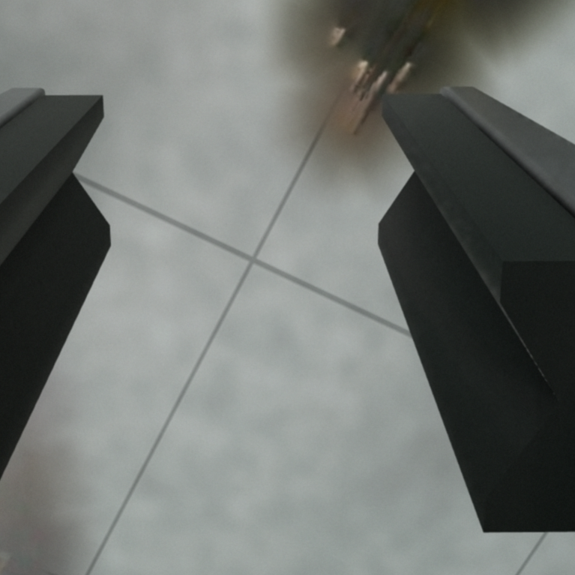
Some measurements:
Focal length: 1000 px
1. please estimate depth for the spot at column 23, row 134
[1] 4.0 inches
[2] 2.5 inches
[1] 4.0 inches
2. Who's closer to the camera, the spot at column 387, row 253 or the spot at column 546, row 322?
[1] the spot at column 546, row 322
[2] the spot at column 387, row 253
[1] the spot at column 546, row 322
3. What depth would a depth sensor at the camera report for the spot at column 447, row 175?
[1] 3.4 inches
[2] 2.2 inches
[1] 3.4 inches
4. In this picture, how far from the camera is the spot at column 487, row 349?
[1] 3.2 inches
[2] 1.5 inches
[3] 0.7 inches
[1] 3.2 inches
5. Let me know whether the spot at column 462, row 469 is farther from the camera than 2 inches.
[1] Yes
[2] No
[1] Yes
6. How much distance separates the camera from the spot at column 522, row 348?
[1] 6.0 inches
[2] 3.0 inches
[3] 2.1 inches
[4] 4.2 inches
[2] 3.0 inches
